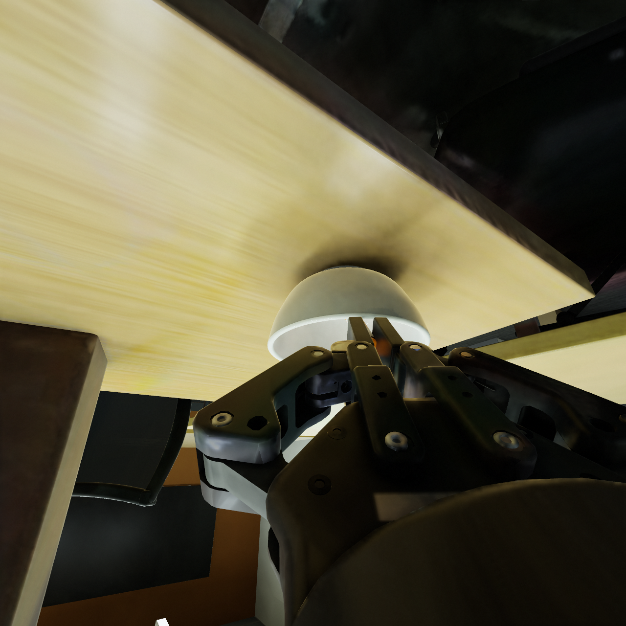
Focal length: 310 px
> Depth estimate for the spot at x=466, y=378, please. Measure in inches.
3.8 inches
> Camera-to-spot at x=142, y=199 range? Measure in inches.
7.4 inches
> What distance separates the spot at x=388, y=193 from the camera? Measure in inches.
7.3 inches
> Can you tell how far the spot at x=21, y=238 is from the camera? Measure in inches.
8.7 inches
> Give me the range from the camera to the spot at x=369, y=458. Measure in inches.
2.9 inches
